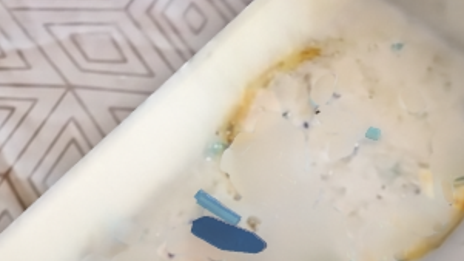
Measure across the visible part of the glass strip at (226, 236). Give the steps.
Physical size ≈ 3.2 cm
Edges: (192, 223), (263, 250)
Size in the image = √((263 - 192)² + (250 - 223)²) = 76 px
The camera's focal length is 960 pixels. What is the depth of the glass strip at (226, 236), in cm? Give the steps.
Depth = focal length × physical size / size in the image = 960 × 3.2 / 76 = 40.4 cm
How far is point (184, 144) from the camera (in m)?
0.41
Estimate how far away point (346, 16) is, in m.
0.43
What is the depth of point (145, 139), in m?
0.41
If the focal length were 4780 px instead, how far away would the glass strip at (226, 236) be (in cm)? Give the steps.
Depth = focal length × physical size / size in the image = 4780 × 3.2 / 76 = 201.3 cm
